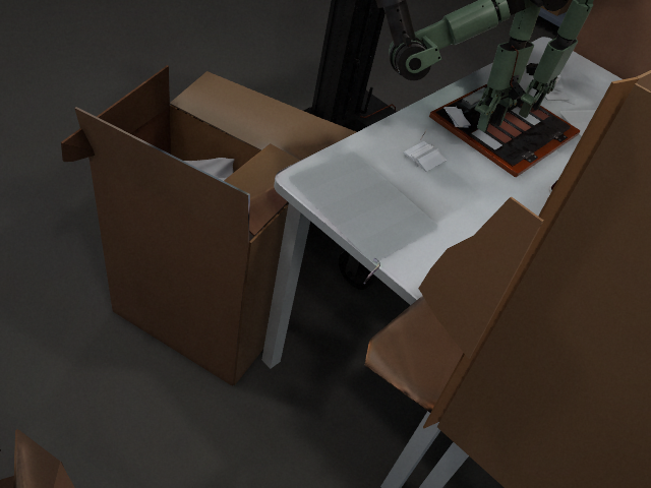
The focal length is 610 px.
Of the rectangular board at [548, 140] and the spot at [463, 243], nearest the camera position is the spot at [463, 243].
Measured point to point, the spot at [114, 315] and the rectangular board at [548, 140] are 134.2 cm apart.
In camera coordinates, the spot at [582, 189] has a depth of 60.5 cm.
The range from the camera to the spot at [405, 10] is 116.8 cm.
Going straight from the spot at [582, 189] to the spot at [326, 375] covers 134.1 cm.
